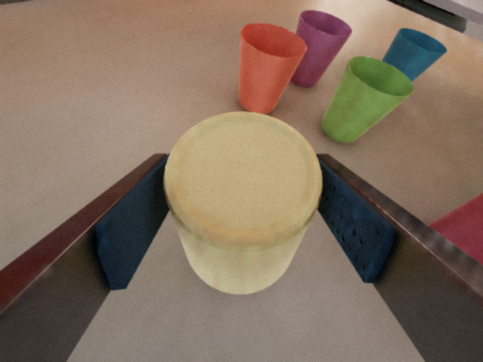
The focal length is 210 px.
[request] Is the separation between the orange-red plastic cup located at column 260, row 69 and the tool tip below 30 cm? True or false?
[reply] true
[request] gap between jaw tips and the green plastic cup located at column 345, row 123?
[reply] 21.4 cm
